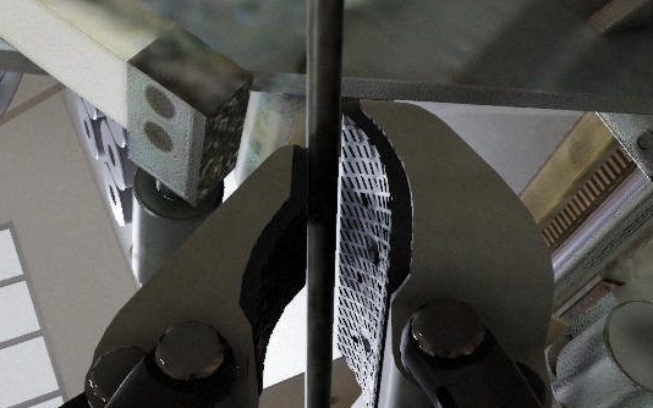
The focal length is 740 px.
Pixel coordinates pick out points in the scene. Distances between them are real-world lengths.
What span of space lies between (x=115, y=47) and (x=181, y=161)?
0.038m

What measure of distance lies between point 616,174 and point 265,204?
0.476 metres

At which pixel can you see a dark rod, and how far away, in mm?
[324, 3], 112 mm

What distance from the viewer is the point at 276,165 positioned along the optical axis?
117mm

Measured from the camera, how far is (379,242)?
10.1cm

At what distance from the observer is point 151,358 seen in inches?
3.36

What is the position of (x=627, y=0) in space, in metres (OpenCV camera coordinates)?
(0.122, -0.083, 0.302)

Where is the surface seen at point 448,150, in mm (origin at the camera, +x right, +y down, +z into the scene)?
(15, -7, 93)

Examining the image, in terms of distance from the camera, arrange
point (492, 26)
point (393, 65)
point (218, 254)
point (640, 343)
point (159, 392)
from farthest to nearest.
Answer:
point (492, 26) → point (393, 65) → point (640, 343) → point (218, 254) → point (159, 392)

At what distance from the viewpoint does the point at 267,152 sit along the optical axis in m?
0.316

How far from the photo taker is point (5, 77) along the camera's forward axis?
0.995 feet

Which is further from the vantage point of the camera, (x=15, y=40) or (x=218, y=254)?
(x=15, y=40)

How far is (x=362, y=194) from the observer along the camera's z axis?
0.103 meters

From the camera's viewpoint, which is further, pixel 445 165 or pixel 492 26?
pixel 492 26

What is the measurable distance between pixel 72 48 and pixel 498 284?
6.43 inches

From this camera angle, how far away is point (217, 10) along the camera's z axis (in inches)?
10.43

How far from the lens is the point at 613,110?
29.5cm

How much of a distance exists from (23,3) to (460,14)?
164 millimetres
